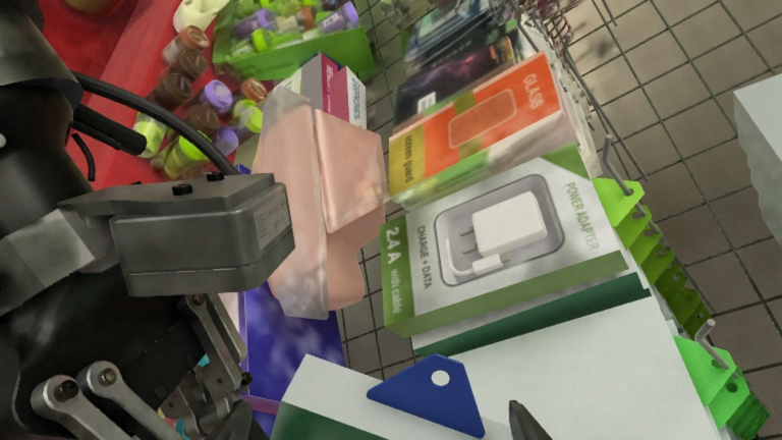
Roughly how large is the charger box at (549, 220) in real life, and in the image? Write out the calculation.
Actual span ≈ 18.4 cm
Edges: (381, 273), (643, 192)
Apparent span = √((643 - 381)² + (273 - 192)²) = 274 px
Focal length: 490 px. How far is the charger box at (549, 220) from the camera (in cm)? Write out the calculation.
Depth = focal length · actual span / apparent span = 490 · 18.4 / 274 = 32.9 cm
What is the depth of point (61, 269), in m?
0.14
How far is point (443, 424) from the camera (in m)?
0.16
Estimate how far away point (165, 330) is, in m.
0.18
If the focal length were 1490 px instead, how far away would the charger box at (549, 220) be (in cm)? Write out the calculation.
Depth = focal length · actual span / apparent span = 1490 · 18.4 / 274 = 100.1 cm
